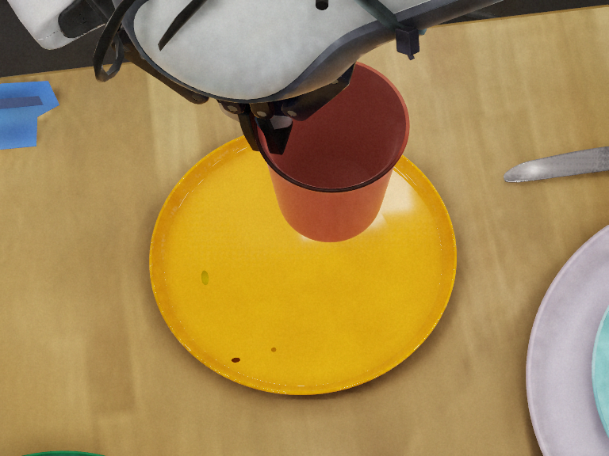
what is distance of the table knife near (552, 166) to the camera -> 116.6 cm.
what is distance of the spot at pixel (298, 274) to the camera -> 113.2 cm.
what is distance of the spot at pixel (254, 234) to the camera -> 114.5 cm.
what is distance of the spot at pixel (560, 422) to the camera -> 108.5 cm.
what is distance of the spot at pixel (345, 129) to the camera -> 107.5 cm.
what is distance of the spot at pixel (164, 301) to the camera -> 112.3 cm.
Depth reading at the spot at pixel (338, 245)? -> 114.0 cm.
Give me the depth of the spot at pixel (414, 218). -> 114.8 cm.
